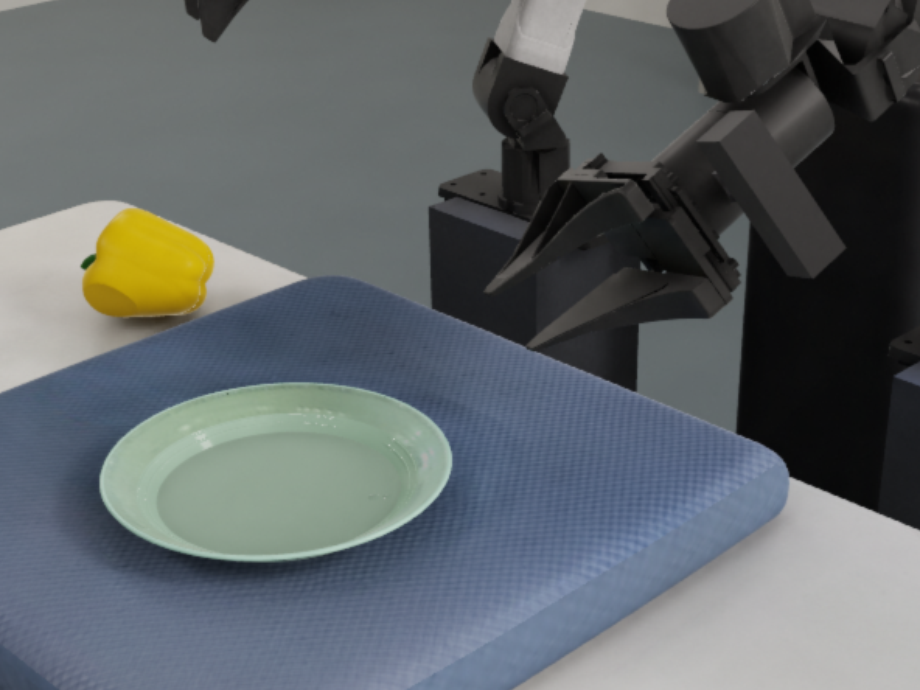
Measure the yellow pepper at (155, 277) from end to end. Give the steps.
Actual size ≈ 9.4 cm
Edge pixels: (96, 248), (203, 301)
Size in the image = √((203 − 96)² + (301 − 248)²) = 119 px
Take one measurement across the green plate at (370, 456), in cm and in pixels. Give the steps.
Actual size ≈ 20.0 cm
Edge pixels: (101, 472), (450, 472)
Size in the image = 450 − 101 = 349 px
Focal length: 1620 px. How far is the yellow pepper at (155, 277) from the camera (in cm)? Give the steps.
Depth = focal length × actual size / size in the image = 1620 × 9.4 / 119 = 128.0 cm
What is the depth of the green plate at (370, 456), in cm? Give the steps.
Depth = focal length × actual size / size in the image = 1620 × 20.0 / 349 = 92.8 cm
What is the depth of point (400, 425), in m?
0.98
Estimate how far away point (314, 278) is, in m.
1.23
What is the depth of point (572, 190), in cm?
91.9
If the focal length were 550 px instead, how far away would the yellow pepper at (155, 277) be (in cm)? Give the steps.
Depth = focal length × actual size / size in the image = 550 × 9.4 / 119 = 43.4 cm
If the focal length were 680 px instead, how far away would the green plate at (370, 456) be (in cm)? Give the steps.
Depth = focal length × actual size / size in the image = 680 × 20.0 / 349 = 39.0 cm
